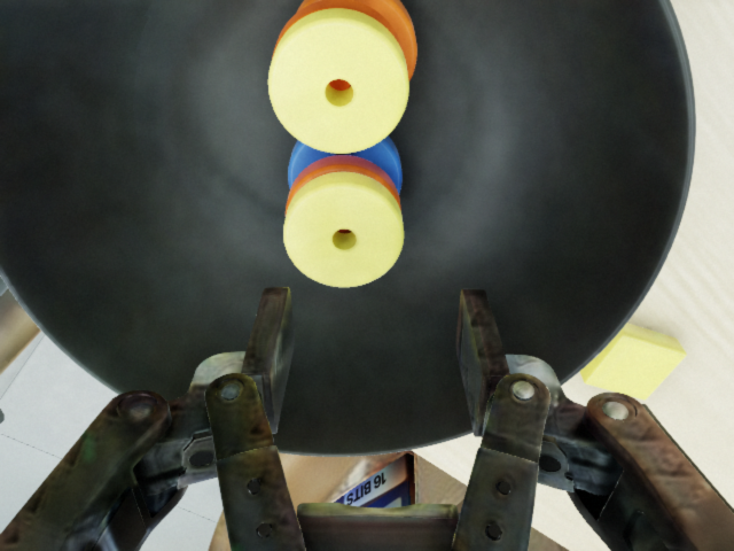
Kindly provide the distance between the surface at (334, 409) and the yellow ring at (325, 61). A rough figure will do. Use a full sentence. The distance from the surface at (334, 409) to the yellow ring at (325, 61) is 11 cm.
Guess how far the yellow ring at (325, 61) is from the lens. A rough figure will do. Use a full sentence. The distance between the lens and the yellow ring at (325, 61) is 15 cm.
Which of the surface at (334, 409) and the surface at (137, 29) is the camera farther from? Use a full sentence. Between the surface at (137, 29) and the surface at (334, 409), the one that lies farther from the camera is the surface at (334, 409).
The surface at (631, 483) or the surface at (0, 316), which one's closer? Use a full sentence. Looking at the surface at (0, 316) and the surface at (631, 483), what sits nearer the lens is the surface at (631, 483).
